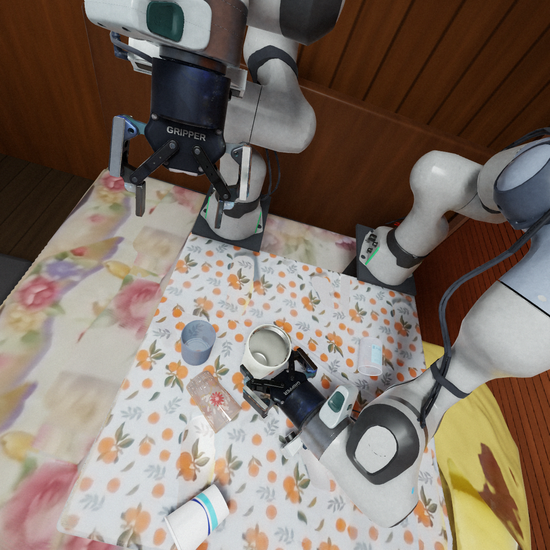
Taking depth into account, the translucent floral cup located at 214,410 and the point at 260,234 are 49.7 centimeters apart.
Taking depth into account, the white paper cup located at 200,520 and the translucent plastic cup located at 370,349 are 48.1 centimeters apart.
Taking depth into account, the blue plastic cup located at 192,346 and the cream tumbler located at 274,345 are 18.5 centimeters apart.
